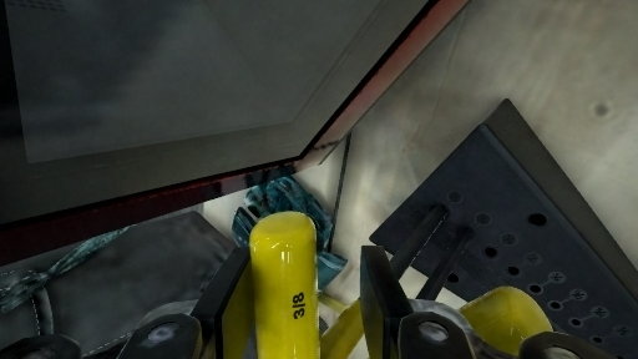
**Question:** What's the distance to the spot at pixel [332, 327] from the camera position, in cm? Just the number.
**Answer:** 12

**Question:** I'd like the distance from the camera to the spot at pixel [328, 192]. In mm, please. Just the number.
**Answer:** 340

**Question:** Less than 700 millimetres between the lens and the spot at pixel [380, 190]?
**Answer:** yes

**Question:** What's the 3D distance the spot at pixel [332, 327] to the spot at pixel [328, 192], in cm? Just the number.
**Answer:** 22

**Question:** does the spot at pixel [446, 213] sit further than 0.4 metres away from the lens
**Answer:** no

